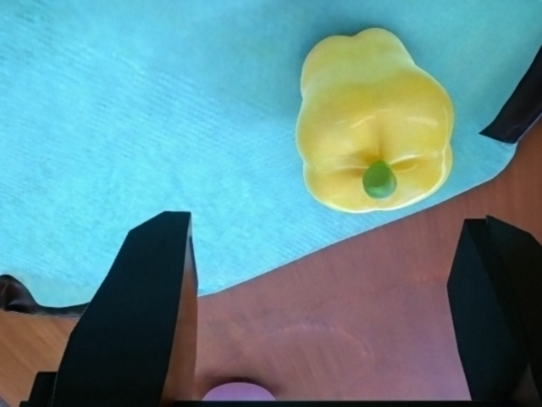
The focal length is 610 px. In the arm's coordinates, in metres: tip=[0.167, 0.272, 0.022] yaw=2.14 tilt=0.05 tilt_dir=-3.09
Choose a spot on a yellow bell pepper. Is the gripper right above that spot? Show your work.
Yellow bell pepper: pixel (355, 145)
Where the gripper would land: (297, 22)
Offset right in the picture ≈ 0.014 m
Offset up in the picture ≈ -0.012 m
Picture right, in the arm's axes = (cos(yaw), sin(yaw)) = (cos(2.14), sin(2.14)) = (-0.539, 0.842)
Picture up, in the arm's axes = (-sin(yaw), cos(yaw)) = (-0.842, -0.539)
Move = offset right × picture right + offset up × picture up = 0.014 × (-0.539, 0.842) + (-0.012) × (-0.842, -0.539) = (0.003, 0.018) m
New position = tip + move = (0.167, 0.272) + (0.003, 0.018) = (0.170, 0.290) m
Length of the move = √(0.003² + 0.018²) = 0.018 m
Lined up (within 0.02 m)? 0.018 < 0.02, so yes
